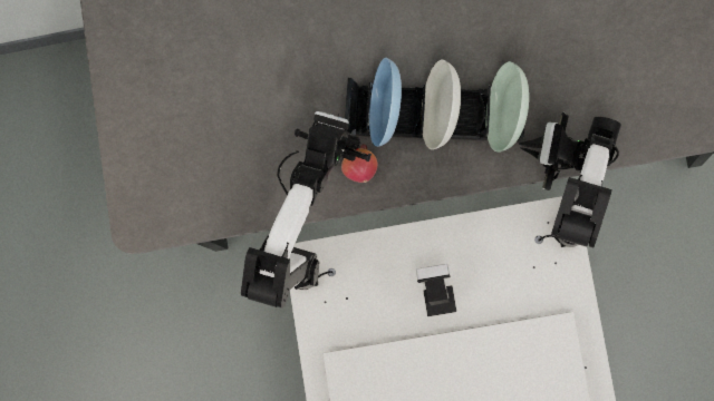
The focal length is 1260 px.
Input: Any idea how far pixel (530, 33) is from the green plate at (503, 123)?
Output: 0.23 m
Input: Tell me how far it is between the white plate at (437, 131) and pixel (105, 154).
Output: 0.78 m
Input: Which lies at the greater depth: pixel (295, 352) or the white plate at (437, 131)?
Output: pixel (295, 352)
